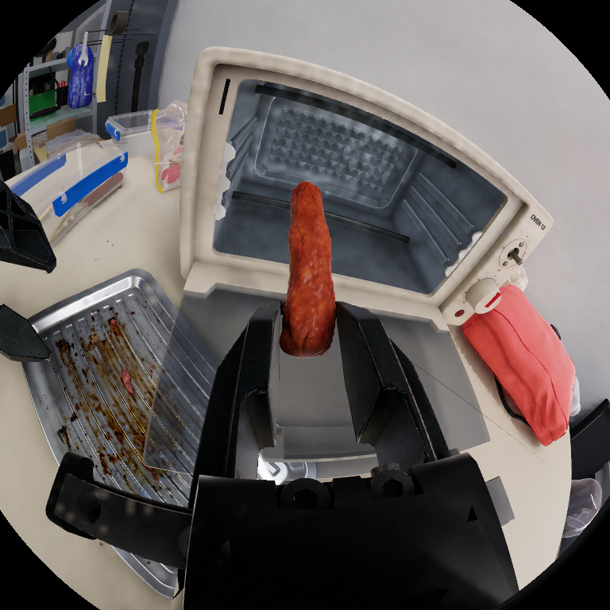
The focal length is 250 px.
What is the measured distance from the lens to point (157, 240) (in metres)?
0.230

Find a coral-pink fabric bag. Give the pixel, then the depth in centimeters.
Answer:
[519,349], 20.4 centimeters

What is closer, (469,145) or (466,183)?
(469,145)

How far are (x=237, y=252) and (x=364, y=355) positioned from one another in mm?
151

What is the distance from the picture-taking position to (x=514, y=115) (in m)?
0.264

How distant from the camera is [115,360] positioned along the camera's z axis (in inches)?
5.54

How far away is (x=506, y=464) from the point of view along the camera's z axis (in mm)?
174

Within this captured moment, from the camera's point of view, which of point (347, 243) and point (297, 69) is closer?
point (297, 69)

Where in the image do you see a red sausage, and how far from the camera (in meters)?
(307, 226), 0.108 meters

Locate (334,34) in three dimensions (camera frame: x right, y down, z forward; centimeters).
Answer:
(6.7, -61.1, 33.3)

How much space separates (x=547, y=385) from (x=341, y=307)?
28.2 centimetres

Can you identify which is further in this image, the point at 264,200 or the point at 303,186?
the point at 264,200

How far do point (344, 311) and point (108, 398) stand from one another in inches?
6.17

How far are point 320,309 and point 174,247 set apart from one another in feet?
0.680

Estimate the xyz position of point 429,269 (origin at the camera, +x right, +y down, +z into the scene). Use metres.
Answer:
(0.129, -0.037, 0.239)

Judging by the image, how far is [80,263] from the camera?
179mm

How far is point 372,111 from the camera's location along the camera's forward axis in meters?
0.107

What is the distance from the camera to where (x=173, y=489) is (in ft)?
0.344

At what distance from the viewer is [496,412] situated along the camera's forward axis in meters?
0.217
